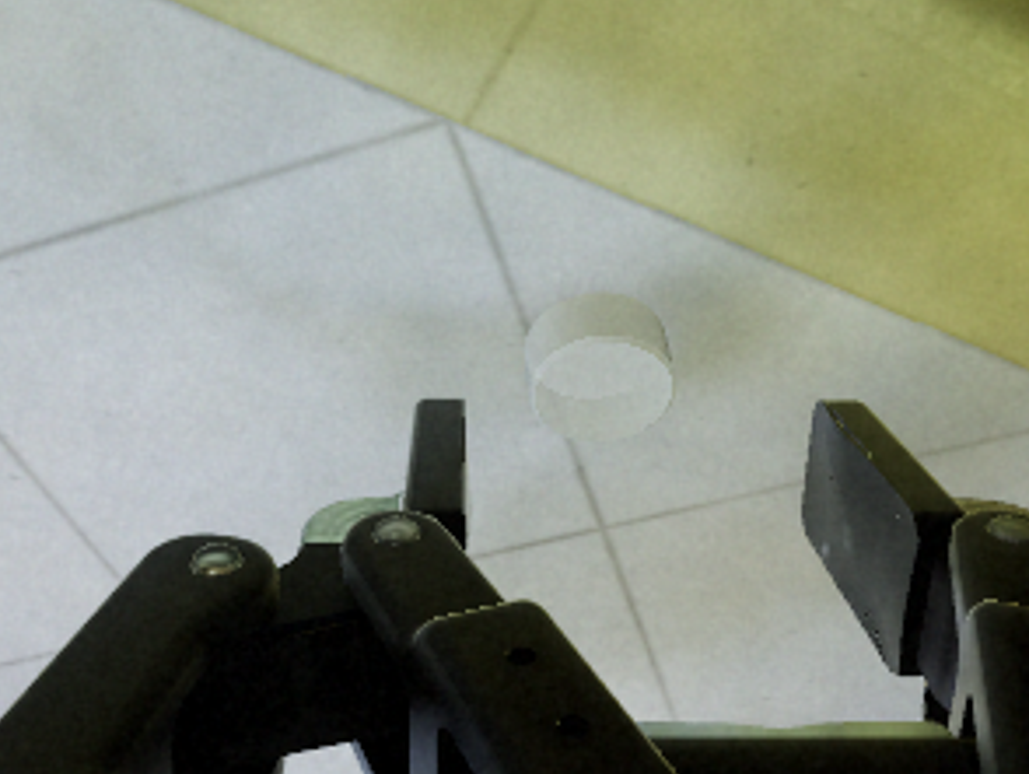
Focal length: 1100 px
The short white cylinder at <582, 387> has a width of 2.6 cm.
